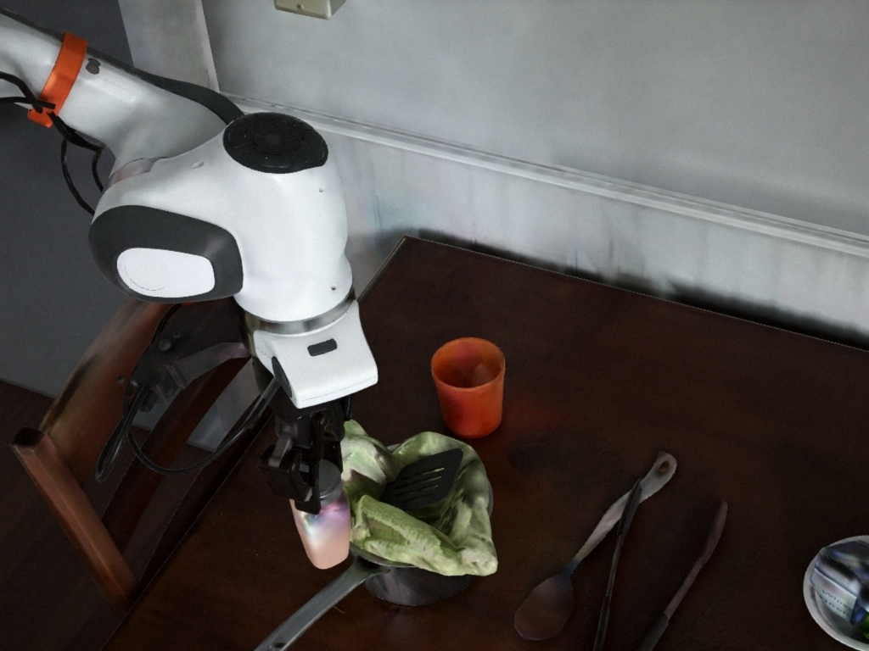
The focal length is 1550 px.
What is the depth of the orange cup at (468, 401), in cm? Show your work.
Physical span ≈ 10.6 cm
Endpoints: (468, 337), (468, 438)
Span in the image = 438 - 337 = 101 px
Distance = focal length · physical span / span in the image = 1550 · 10.6 / 101 = 162.7 cm
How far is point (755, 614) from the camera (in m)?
1.444
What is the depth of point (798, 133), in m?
1.576
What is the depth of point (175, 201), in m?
1.050
